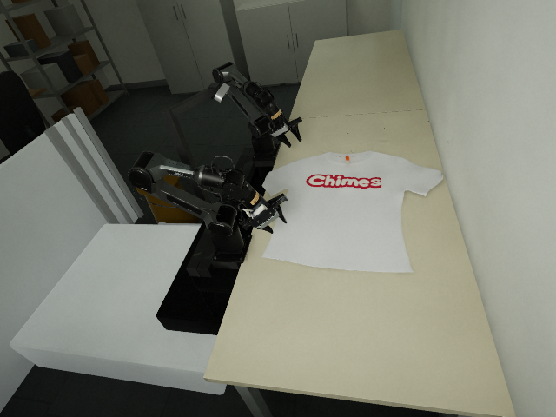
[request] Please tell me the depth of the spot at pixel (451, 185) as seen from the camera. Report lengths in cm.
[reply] 118.8
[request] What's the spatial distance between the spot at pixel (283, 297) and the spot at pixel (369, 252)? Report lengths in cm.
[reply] 30.9
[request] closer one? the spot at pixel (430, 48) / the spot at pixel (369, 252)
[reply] spot at pixel (369, 252)
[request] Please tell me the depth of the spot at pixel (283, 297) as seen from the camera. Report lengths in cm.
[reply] 98.9
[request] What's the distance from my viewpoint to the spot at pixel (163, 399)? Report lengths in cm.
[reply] 156.6
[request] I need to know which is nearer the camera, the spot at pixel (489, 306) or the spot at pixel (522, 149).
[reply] spot at pixel (522, 149)
